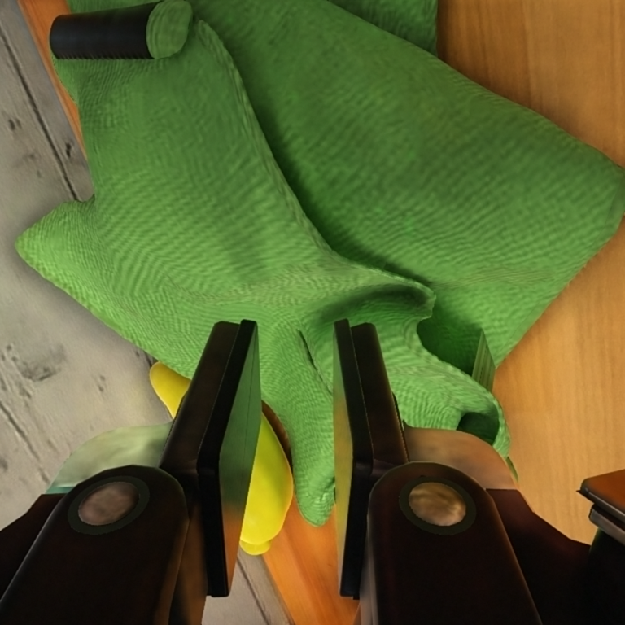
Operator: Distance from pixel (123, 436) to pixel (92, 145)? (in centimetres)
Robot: 7.9 centimetres
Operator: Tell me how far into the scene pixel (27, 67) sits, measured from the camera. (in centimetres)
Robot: 15.8 centimetres
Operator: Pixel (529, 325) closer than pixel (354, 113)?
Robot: no
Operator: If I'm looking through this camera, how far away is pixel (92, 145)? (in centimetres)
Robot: 11.4 centimetres
